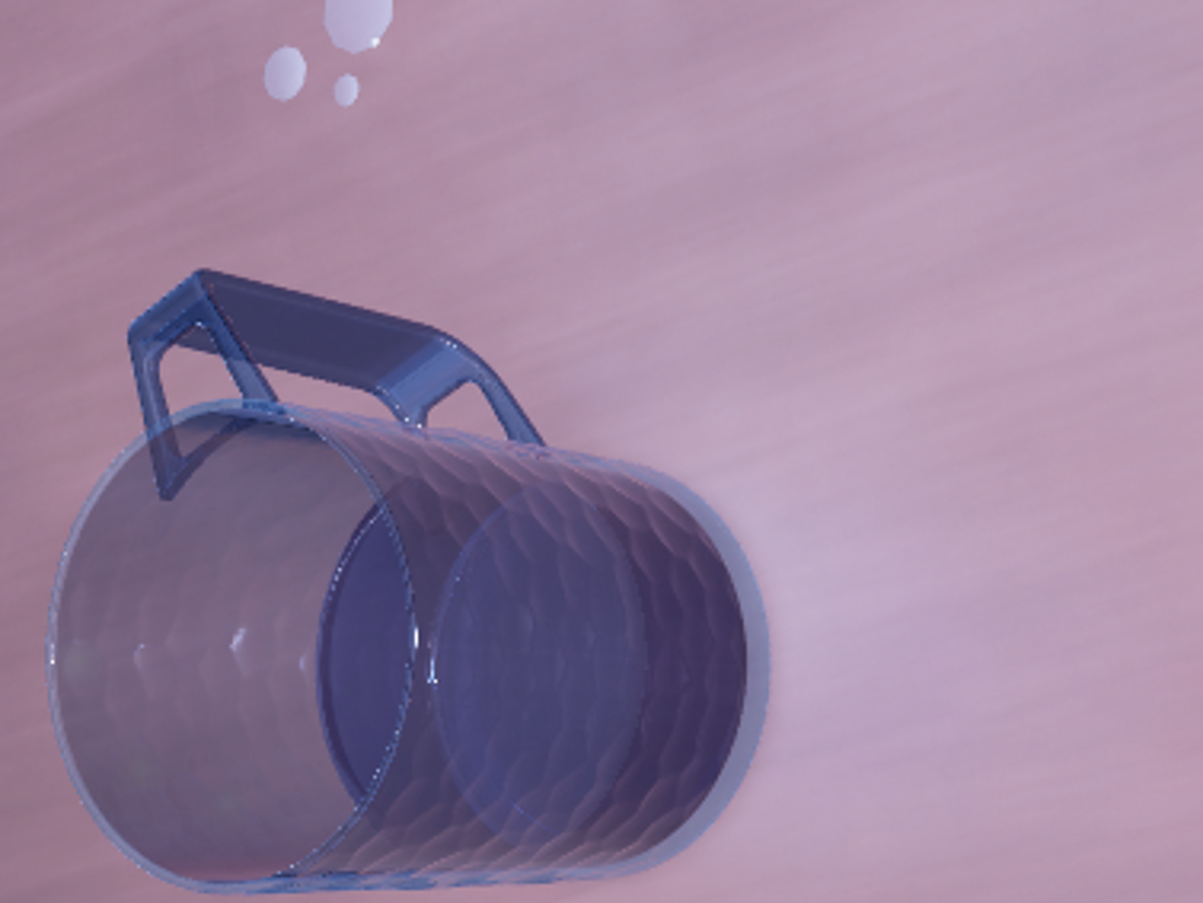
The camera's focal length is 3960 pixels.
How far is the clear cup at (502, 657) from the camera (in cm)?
65.3
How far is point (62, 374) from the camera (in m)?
0.766
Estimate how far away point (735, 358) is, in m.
0.666
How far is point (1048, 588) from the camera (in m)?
0.624
